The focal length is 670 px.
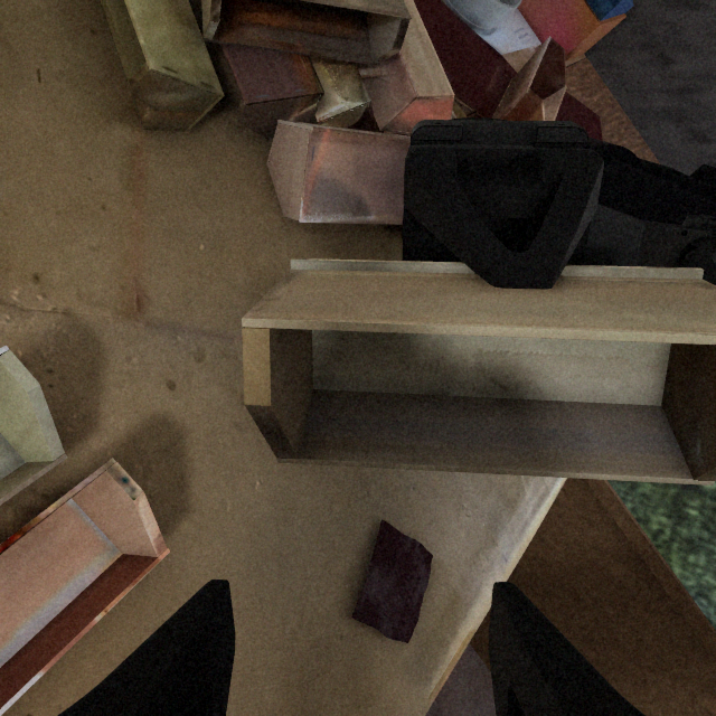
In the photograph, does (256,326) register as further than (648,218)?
No

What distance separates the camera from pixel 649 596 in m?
1.275

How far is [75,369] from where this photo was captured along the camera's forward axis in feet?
1.124

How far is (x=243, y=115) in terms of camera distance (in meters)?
0.440

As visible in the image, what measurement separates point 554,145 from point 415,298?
0.122 meters

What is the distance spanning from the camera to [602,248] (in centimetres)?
27.3

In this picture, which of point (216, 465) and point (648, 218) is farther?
point (216, 465)

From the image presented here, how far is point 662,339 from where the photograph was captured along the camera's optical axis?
5.45 inches

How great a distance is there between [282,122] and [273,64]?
0.037 m

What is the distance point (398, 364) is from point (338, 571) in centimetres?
21.7

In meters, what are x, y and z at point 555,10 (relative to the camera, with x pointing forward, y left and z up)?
(0.784, -0.233, 0.410)

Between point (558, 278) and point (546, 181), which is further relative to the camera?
point (546, 181)

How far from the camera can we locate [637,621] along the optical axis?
1325 millimetres

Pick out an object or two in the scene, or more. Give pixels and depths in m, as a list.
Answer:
- pale wooden box (543,355): 0.203 m
- light pink box (339,187): 0.457 m
- green brown box (165,103): 0.405 m
- red box (115,542): 0.315 m
- dark red sandpaper (384,601): 0.390 m

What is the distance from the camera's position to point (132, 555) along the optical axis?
1.023ft

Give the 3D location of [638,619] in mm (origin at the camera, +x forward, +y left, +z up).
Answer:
(1320, -556, -518)

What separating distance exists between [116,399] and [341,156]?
0.220m

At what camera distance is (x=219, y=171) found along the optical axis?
1.463 feet
